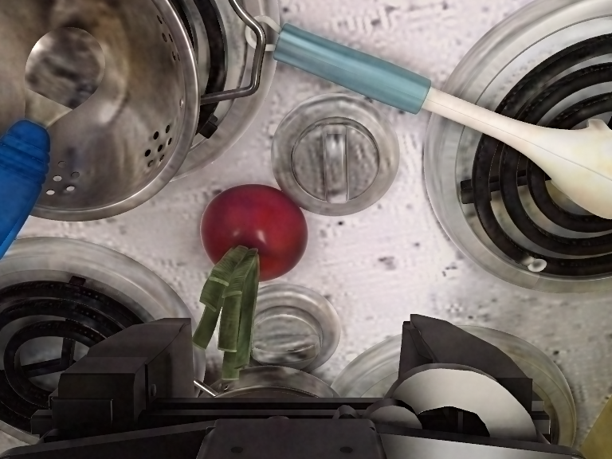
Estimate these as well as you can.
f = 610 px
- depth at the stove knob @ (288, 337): 29.0 cm.
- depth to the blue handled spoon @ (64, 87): 21.1 cm.
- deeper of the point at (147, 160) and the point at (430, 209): The point at (430, 209).
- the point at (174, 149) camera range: 20.0 cm.
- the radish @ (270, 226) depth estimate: 25.7 cm.
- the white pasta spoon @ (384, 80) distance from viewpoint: 22.0 cm.
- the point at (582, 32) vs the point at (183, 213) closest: The point at (582, 32).
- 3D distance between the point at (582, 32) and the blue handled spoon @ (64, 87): 19.0 cm.
